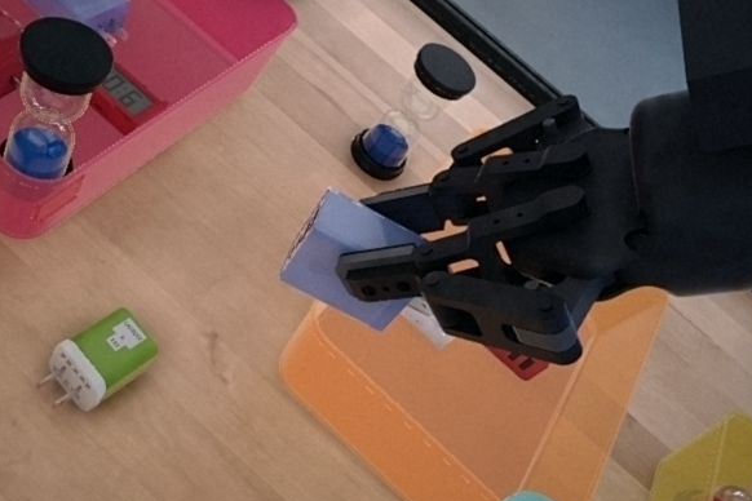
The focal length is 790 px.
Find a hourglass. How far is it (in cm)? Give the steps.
Position in the image: (384, 160)
Endpoints: (367, 174), (458, 53)
Size in pixels = sqrt((458 - 367)**2 + (174 - 53)**2) = 151 px
Physical size ~ 11.0 cm
Distance from the camera = focal length * physical size / size in pixels = 790 * 11.0 / 151 = 57.5 cm
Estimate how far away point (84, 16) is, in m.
0.52
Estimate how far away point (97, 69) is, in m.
0.39
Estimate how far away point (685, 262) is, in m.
0.27
